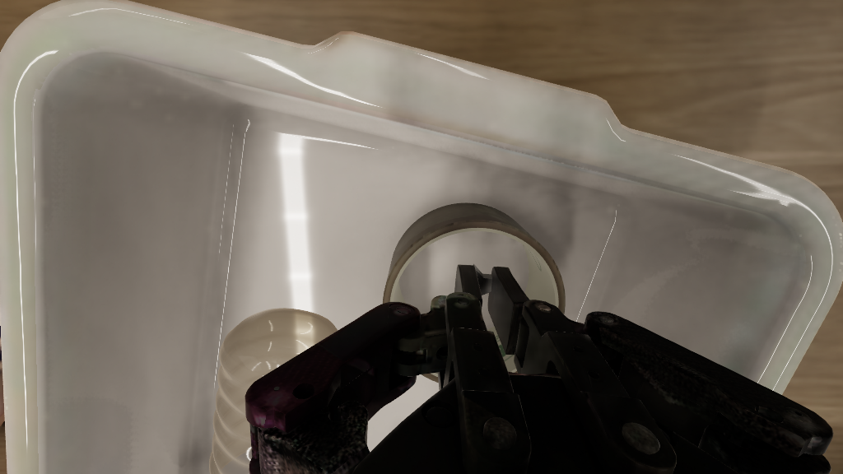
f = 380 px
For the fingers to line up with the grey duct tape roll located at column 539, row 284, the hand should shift 0.036 m to the right.
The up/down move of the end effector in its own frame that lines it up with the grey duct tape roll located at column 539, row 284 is 0.011 m down.
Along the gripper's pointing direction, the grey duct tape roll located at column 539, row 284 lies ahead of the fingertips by 0.025 m.
